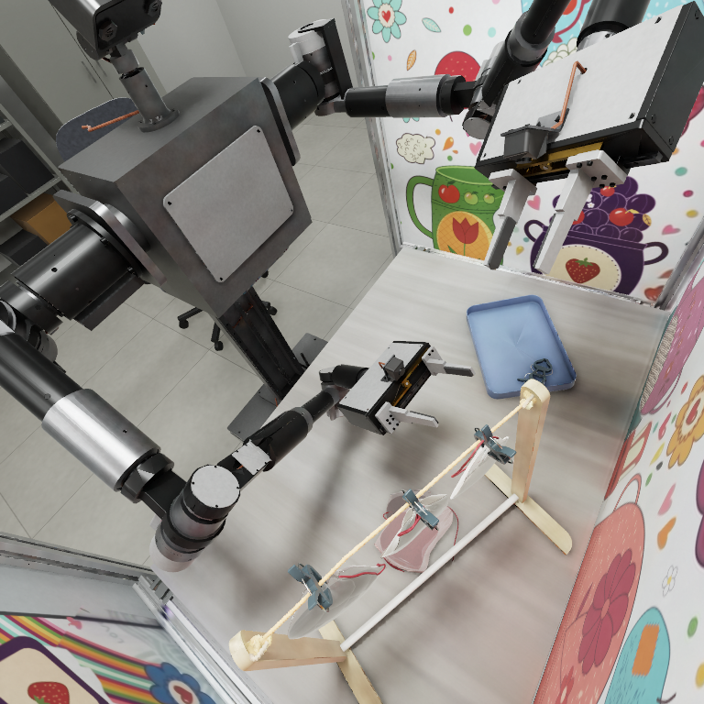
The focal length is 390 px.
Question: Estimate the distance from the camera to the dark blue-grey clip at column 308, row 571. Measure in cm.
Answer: 35.2

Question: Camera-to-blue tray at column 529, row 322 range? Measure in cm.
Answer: 98.6

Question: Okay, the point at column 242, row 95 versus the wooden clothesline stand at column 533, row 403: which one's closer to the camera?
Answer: wooden clothesline stand at column 533, row 403

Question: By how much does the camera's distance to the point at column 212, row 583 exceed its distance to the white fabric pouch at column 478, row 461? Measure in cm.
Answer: 39.7

